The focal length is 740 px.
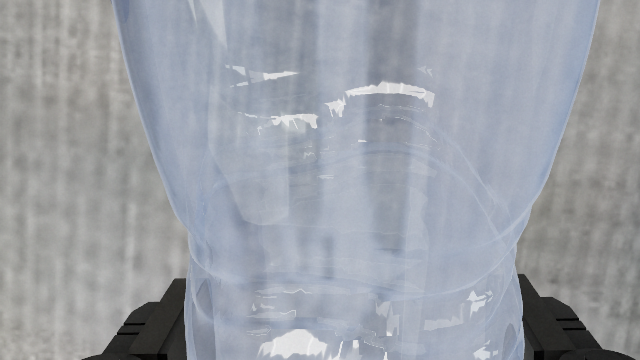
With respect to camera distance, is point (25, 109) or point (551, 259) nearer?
point (25, 109)

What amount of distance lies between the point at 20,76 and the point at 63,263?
0.06 m

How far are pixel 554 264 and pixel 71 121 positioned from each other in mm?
168

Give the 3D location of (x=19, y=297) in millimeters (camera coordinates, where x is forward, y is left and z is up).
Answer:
(245, 99, -39)

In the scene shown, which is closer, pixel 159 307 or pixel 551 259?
pixel 159 307

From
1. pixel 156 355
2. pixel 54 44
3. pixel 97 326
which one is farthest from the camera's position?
pixel 97 326

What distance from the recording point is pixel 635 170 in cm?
25.0

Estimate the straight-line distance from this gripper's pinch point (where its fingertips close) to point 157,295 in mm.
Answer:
114

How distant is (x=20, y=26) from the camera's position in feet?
0.74

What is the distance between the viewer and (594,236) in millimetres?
255

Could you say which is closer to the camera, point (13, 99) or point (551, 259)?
point (13, 99)

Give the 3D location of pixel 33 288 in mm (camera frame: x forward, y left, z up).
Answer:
(244, 95, -36)

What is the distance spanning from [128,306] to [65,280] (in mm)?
22

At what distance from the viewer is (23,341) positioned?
0.25 meters

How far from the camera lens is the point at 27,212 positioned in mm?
239

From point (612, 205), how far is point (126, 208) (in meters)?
0.16

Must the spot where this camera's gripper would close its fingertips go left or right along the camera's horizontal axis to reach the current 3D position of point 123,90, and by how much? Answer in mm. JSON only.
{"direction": "left", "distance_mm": 68}

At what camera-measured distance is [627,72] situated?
24.3cm

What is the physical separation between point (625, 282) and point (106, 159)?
182 mm

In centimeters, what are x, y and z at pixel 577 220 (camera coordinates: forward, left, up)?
(25.3, -8.8, -1.4)

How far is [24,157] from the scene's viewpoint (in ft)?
0.77

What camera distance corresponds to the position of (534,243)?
0.831ft

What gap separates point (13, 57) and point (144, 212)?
62 millimetres

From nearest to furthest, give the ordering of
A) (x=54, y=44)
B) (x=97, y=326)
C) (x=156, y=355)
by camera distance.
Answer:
(x=156, y=355) < (x=54, y=44) < (x=97, y=326)

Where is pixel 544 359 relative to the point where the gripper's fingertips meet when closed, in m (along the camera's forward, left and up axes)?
(-0.037, -0.029, 0.002)

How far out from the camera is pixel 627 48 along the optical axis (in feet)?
0.79

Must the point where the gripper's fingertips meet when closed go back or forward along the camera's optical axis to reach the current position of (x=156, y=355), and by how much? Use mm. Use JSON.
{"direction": "back", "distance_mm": 35}
